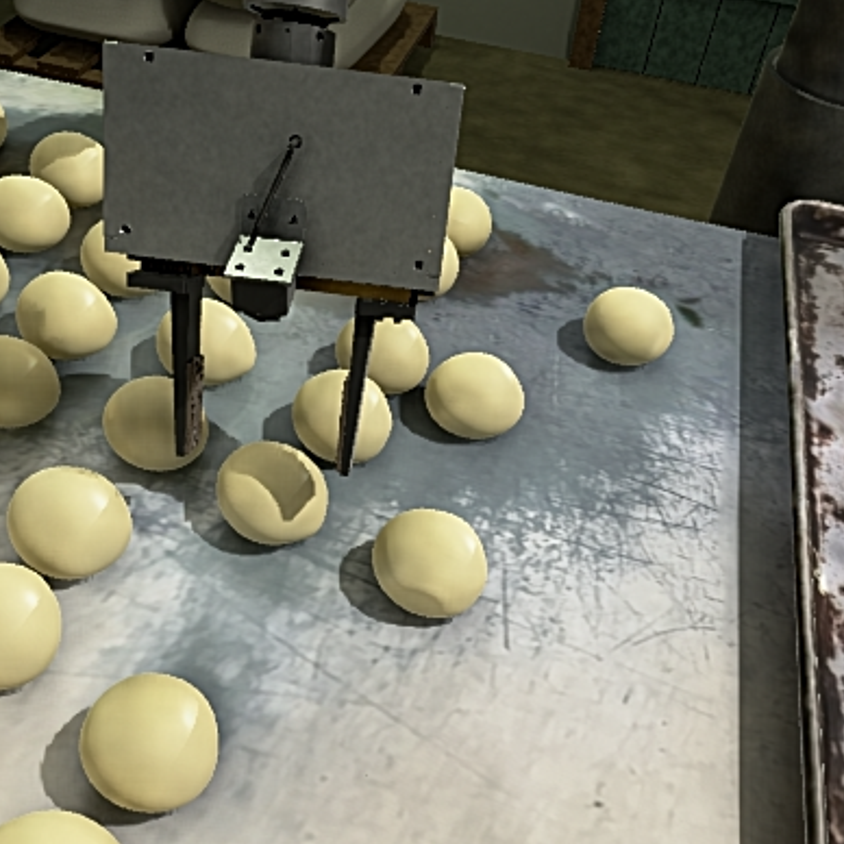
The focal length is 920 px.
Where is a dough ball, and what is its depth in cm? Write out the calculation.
Pixel: (157, 764)
Opposite edges: (147, 672), (147, 810)
Apparent size = 810 - 672 = 138 px
Actual size ≈ 5.8 cm
Distance = focal length · actual size / apparent size = 920 · 5.8 / 138 = 38.7 cm
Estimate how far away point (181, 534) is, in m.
0.492
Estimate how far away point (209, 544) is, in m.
0.489
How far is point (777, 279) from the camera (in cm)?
69.7
